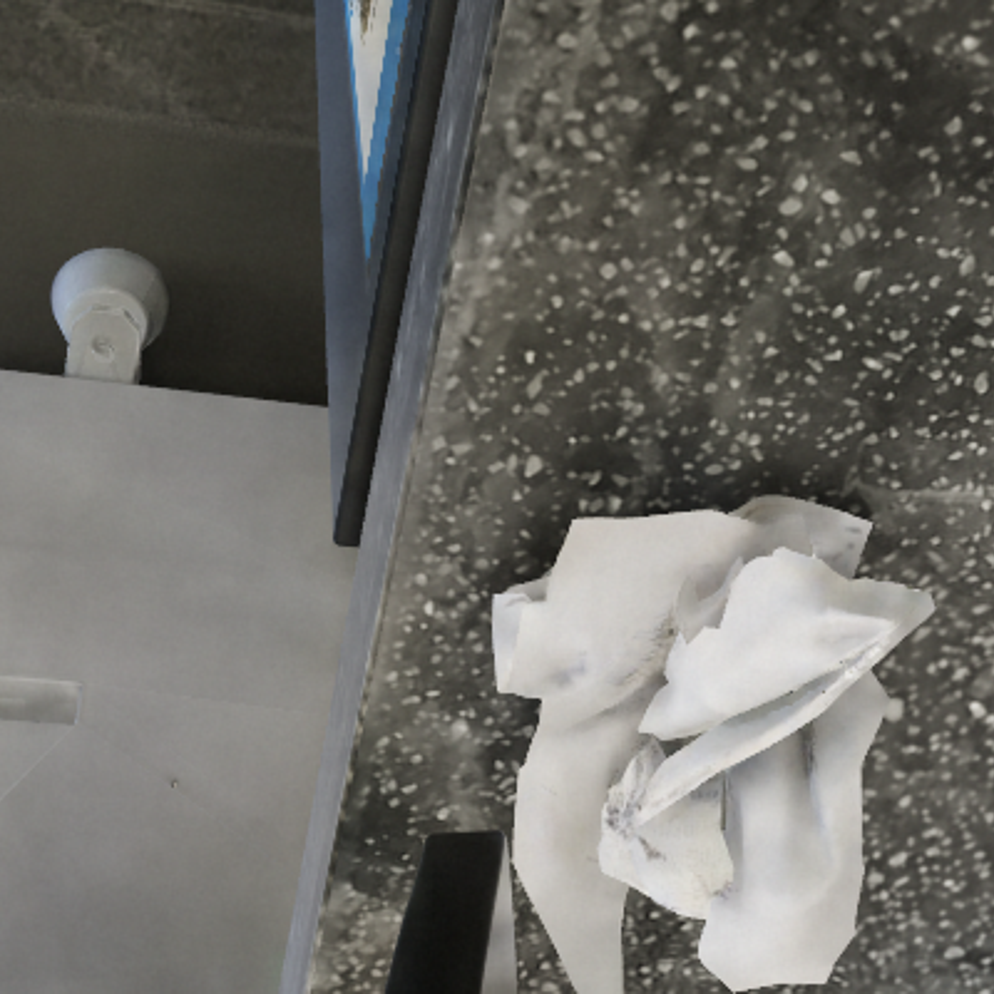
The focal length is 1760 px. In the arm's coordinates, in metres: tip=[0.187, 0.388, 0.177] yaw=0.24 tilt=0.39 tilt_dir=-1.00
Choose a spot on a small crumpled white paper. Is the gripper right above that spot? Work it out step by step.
Small crumpled white paper: at (771, 726)
Going straight down, the gripper lands at: (714, 273)
Offset right in the picture ~ -0.001 m
Offset up in the picture ~ -0.047 m
Picture right, in the arm's axes = (cos(yaw), sin(yaw)) = (cos(0.24), sin(0.24)) = (0.971, 0.238)
Picture up, in the arm's axes = (-sin(yaw), cos(yaw)) = (-0.238, 0.971)
Move = offset right * picture right + offset up * picture up = -0.001 * (0.971, 0.238) + (-0.047) * (-0.238, 0.971) = (0.010, -0.046) m
New position = tip + move = (0.187, 0.388) + (0.010, -0.046) = (0.197, 0.342) m
Distance to move = sqrt(0.010**2 + (-0.046)**2) = 0.047 m
Lined up (within 0.02 m)? 0.047 >= 0.02, so no
